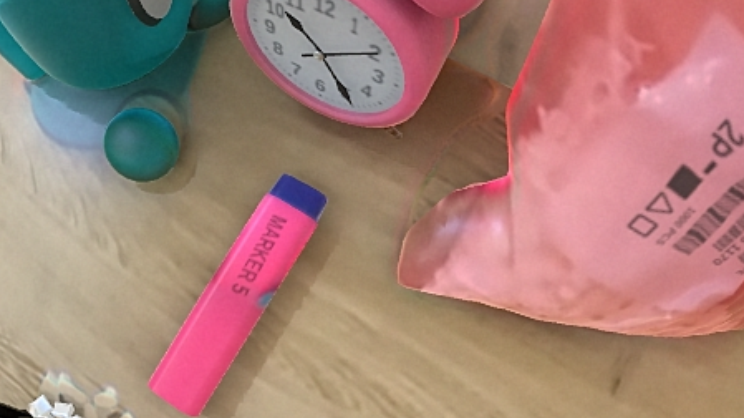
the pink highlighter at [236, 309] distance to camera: 173 mm
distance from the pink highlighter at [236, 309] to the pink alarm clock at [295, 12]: 117 mm
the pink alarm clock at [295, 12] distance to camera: 154 mm
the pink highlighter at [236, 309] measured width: 25 mm
